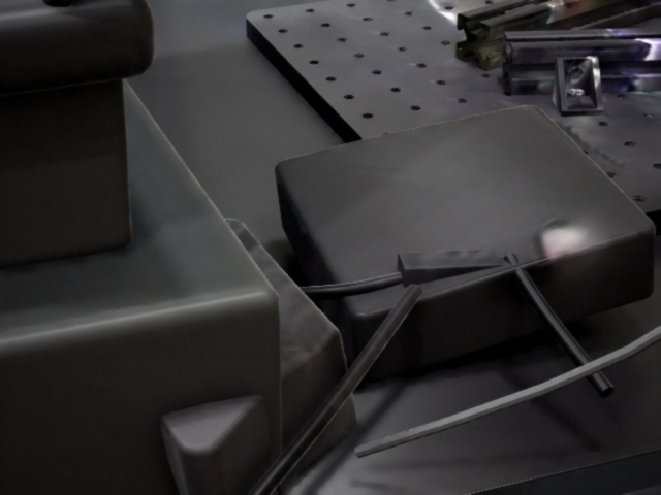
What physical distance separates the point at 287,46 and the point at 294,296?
12.79 inches

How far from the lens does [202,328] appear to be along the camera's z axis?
452mm

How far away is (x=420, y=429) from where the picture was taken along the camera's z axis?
1.608 feet

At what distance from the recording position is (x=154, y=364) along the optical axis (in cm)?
45.2

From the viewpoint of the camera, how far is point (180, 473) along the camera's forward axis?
46.3 cm

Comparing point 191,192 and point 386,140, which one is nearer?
point 191,192

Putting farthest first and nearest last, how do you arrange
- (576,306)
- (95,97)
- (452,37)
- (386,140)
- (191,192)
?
1. (452,37)
2. (386,140)
3. (576,306)
4. (191,192)
5. (95,97)

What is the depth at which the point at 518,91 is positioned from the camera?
0.760 meters

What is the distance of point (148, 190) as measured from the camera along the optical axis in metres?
0.519

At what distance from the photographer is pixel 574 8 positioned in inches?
31.99

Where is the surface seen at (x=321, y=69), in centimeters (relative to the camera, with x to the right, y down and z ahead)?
(-0.5, -9.3, 79.5)

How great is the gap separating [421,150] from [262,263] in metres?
0.111

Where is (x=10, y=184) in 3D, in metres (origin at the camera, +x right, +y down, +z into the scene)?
(-0.095, -0.019, 0.453)

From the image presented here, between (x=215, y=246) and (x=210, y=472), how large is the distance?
73 millimetres

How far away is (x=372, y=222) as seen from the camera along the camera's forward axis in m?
0.588

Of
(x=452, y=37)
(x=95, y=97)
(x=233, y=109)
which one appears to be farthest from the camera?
(x=452, y=37)

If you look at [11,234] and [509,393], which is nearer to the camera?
[11,234]

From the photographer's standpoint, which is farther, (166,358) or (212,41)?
(212,41)

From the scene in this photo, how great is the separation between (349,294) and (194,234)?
80mm

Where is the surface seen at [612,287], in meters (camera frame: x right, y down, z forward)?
(0.106, 0.015, 0.567)

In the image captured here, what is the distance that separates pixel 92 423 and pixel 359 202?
183 mm

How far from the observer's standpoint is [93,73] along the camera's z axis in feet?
1.404

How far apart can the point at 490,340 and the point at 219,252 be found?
0.419 feet
